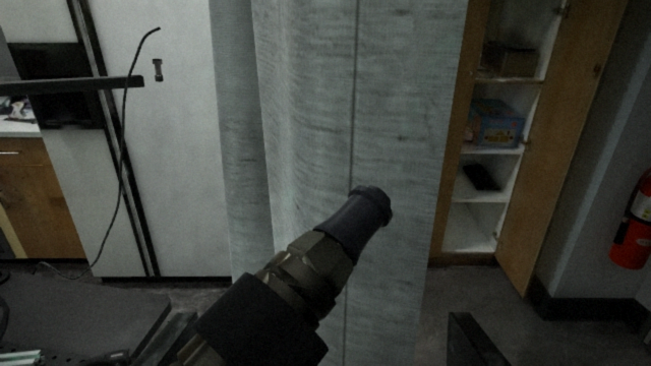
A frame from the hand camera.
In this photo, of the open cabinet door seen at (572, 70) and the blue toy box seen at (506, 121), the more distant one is the blue toy box.
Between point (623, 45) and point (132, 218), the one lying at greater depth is point (132, 218).
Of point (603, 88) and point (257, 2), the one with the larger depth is point (603, 88).
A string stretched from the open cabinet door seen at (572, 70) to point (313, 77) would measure 1.72 m.
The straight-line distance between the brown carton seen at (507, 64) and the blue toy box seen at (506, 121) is 0.28 m.
